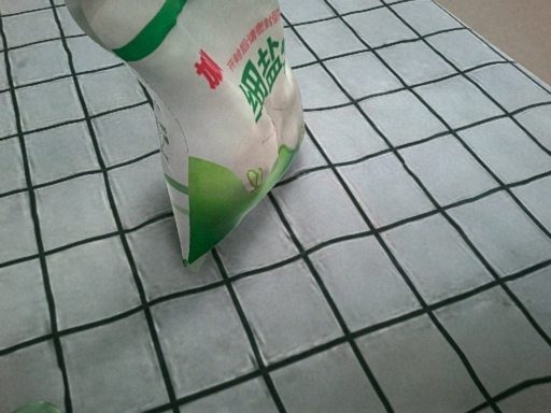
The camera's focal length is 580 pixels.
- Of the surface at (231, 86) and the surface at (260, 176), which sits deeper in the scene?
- The surface at (260, 176)
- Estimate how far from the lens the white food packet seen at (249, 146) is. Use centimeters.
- 23.0 cm
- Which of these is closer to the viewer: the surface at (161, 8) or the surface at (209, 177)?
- The surface at (161, 8)
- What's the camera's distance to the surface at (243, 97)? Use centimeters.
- 22.1 cm
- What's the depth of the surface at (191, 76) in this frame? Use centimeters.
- 20.1 cm
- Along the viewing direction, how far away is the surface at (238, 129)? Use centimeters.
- 22.3 cm
